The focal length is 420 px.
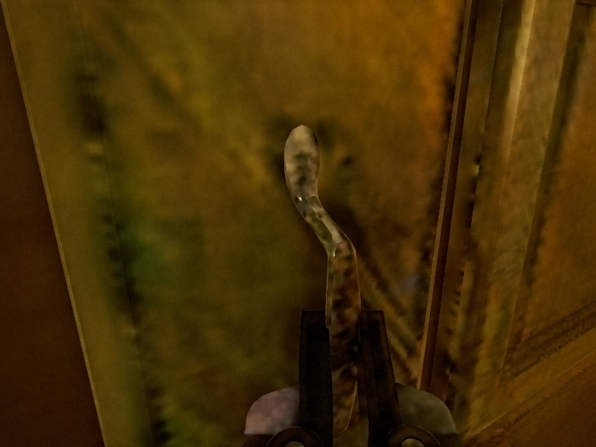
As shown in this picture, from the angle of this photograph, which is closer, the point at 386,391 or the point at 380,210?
the point at 386,391

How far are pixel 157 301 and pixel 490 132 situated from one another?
0.507ft

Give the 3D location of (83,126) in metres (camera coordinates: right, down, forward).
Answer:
(-0.045, -0.020, 0.091)

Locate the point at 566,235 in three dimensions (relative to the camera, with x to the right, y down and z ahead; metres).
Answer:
(0.171, 0.008, 0.257)

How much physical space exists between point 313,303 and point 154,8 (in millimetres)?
94

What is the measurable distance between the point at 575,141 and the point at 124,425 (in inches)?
10.03

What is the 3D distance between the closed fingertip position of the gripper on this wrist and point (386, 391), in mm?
31

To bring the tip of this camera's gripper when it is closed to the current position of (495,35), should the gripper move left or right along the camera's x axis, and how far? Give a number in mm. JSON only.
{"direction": "right", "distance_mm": 69}

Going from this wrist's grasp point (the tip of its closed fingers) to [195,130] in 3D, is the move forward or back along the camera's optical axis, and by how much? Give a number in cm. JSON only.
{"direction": "back", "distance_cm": 2.5}

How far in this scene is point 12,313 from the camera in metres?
0.122

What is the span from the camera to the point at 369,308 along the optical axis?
0.504 ft

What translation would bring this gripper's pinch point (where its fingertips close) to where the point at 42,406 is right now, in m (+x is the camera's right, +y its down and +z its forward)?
(-0.093, 0.023, 0.009)

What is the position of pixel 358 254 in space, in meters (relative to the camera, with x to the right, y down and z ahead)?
(0.021, 0.010, 0.142)

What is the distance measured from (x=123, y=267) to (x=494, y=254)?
0.173 meters

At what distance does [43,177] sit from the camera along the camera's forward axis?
9.6cm

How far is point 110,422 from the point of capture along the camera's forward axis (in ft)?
0.397

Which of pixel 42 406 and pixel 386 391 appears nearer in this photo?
pixel 386 391

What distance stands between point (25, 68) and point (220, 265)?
61 mm

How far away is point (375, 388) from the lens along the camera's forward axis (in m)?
0.096

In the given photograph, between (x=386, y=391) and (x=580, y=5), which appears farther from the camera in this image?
(x=580, y=5)

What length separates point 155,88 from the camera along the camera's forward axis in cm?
9.3

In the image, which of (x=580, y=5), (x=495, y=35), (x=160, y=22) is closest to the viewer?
(x=160, y=22)

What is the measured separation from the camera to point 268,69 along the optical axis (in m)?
0.105

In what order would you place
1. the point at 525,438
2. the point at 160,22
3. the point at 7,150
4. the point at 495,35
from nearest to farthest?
the point at 160,22
the point at 7,150
the point at 495,35
the point at 525,438

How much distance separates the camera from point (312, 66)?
0.363ft

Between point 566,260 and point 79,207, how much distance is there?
286mm

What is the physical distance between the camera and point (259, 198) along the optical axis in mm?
115
